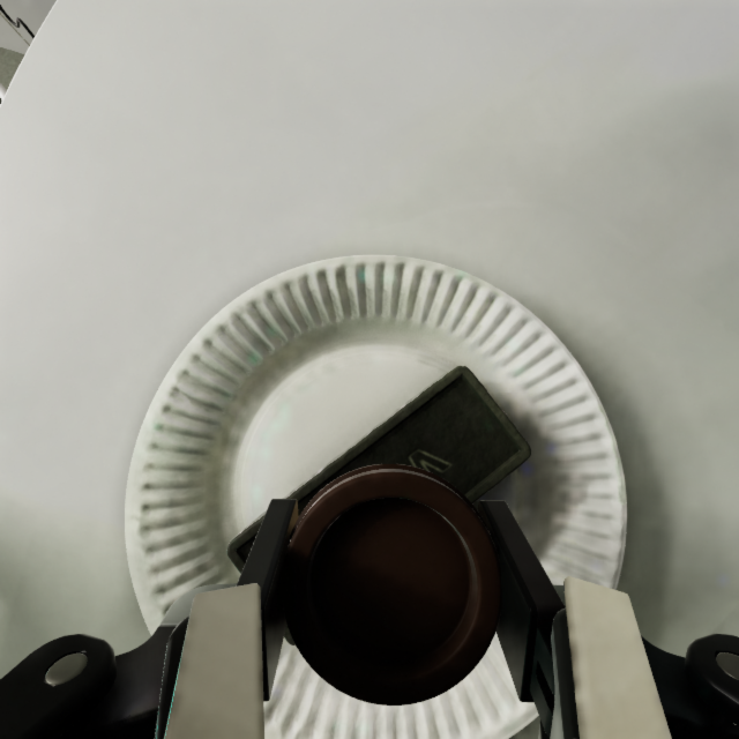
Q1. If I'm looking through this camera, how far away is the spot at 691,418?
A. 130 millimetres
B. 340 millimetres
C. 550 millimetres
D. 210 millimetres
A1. D. 210 millimetres

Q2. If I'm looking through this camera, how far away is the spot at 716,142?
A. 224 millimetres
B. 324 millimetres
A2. A. 224 millimetres

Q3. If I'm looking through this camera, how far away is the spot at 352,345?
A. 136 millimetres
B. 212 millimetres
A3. B. 212 millimetres

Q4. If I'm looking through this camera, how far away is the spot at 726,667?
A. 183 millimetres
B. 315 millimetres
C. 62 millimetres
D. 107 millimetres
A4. C. 62 millimetres

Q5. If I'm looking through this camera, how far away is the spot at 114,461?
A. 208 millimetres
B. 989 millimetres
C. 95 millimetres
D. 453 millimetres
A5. A. 208 millimetres

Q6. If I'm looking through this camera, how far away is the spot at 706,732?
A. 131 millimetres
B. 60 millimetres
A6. B. 60 millimetres

